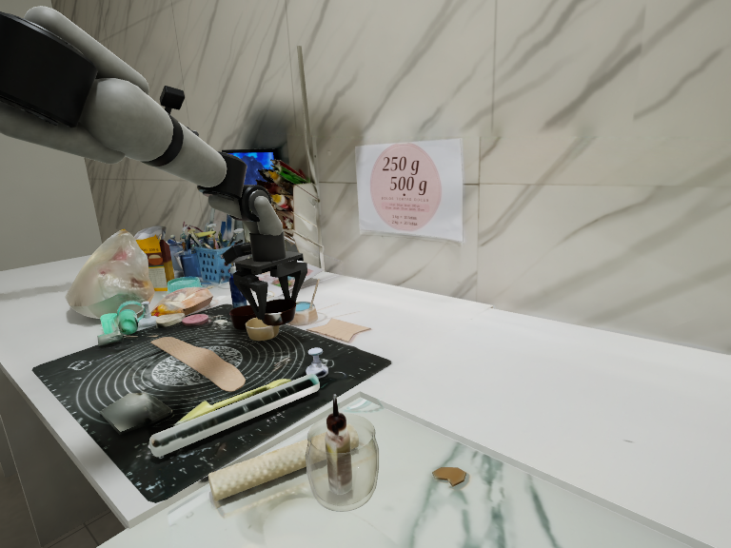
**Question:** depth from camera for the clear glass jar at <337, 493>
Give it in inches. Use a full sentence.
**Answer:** From the lens, the clear glass jar at <337, 493> is about 16.9 inches away.

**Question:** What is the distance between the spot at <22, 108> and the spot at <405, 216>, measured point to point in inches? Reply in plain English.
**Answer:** Straight-line distance, the spot at <22, 108> to the spot at <405, 216>: 31.6 inches.

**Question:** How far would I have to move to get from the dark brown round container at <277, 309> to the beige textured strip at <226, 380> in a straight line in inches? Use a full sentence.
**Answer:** The dark brown round container at <277, 309> and the beige textured strip at <226, 380> are 6.4 inches apart.

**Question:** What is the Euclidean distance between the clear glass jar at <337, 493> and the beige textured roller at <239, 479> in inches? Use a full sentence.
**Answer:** The actual distance between the clear glass jar at <337, 493> and the beige textured roller at <239, 479> is close to 4.4 inches.

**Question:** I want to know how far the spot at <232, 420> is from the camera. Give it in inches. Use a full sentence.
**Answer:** The spot at <232, 420> is at a depth of 22.0 inches.

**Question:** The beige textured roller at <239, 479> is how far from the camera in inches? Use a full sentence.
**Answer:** The estimated depth of the beige textured roller at <239, 479> from the camera is 18.3 inches.

